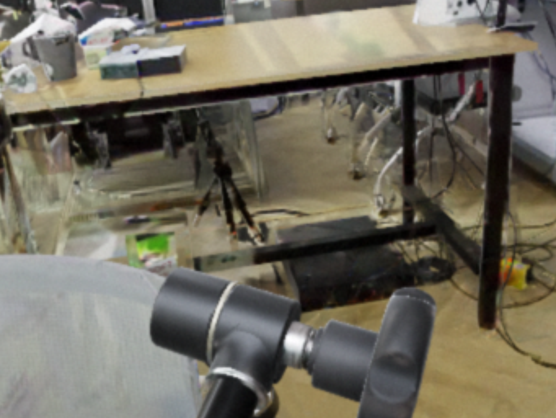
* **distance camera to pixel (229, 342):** 0.271 m
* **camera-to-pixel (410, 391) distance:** 0.240 m
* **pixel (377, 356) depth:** 0.245 m
